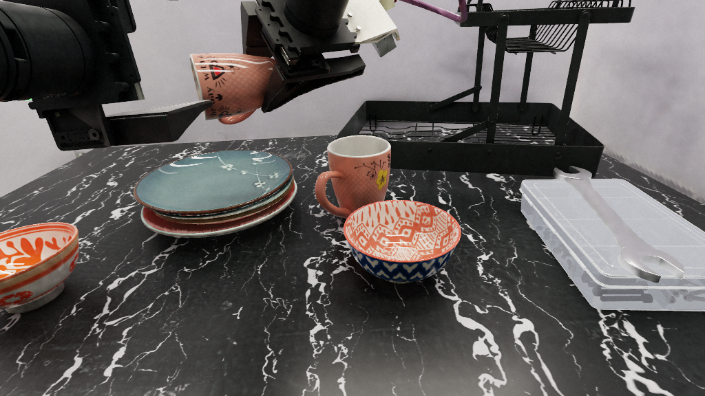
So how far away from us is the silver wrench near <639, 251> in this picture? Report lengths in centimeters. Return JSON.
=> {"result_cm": 30.7}
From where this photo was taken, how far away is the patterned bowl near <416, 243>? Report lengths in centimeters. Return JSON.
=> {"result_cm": 39.6}
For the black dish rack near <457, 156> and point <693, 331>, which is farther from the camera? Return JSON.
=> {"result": "black dish rack near <457, 156>"}
